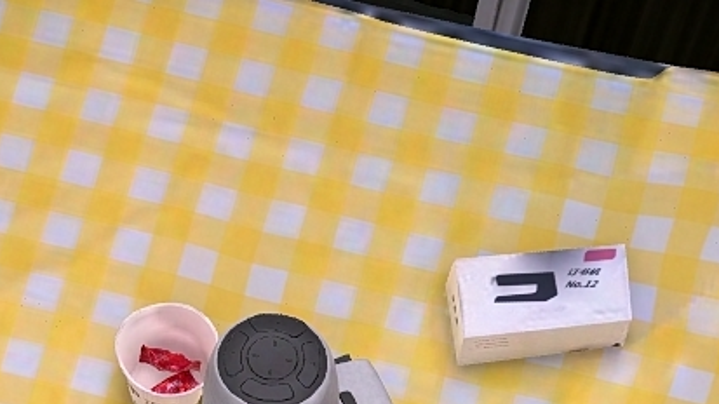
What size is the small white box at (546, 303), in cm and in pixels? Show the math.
Actual size ≈ 13.6 cm
Edge pixels: (449, 312), (630, 297)
Size in pixels = √((630 - 449)² + (312 - 297)²) = 182 px
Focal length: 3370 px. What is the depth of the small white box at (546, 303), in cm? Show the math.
Distance from the camera = focal length × actual size / size in pixels = 3370 × 13.6 / 182 = 251.8 cm
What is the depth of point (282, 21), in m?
2.65
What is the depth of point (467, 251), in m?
2.59
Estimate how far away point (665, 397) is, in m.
2.56
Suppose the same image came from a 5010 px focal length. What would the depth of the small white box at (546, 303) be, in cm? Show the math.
Distance from the camera = focal length × actual size / size in pixels = 5010 × 13.6 / 182 = 374.4 cm
